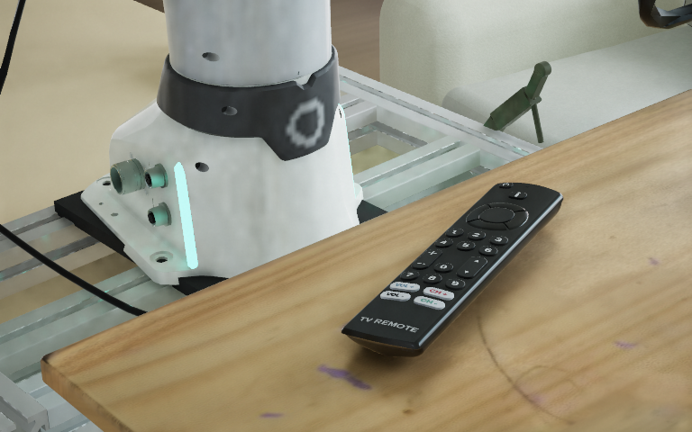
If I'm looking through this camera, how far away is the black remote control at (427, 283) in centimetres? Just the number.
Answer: 66
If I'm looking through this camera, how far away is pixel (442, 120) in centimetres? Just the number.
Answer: 128
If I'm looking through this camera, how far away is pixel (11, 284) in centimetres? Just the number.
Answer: 111
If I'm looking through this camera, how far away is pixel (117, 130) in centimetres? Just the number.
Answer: 111
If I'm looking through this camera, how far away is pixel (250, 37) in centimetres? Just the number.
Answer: 97
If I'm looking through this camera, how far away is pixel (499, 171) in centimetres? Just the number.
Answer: 80
